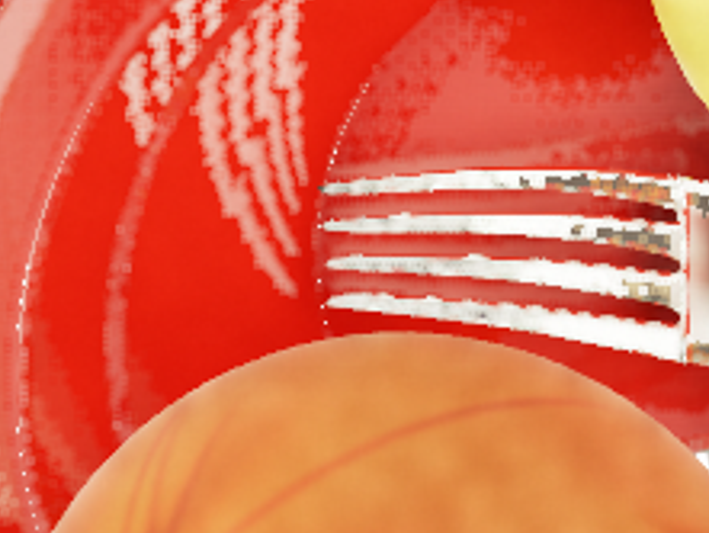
Tell me whether point 245,187 is closer to the camera than point 405,492. Reply YES or NO.
Answer:
NO.
Which is nearer to the camera, would you say: point 344,460 or point 296,306?
Answer:
Point 344,460.
Identify whichever of point 656,94 and point 203,470 lies farther from the camera.
Answer:
Point 656,94.
Point 550,14 is how far from the camera?
Answer:
About 286 mm.
Roughly how far is point 656,94 from point 405,492 in the actual scene?
Answer:
About 149 mm.
Next, the distance between point 296,306 and point 550,14.
Answer:
About 51 mm.
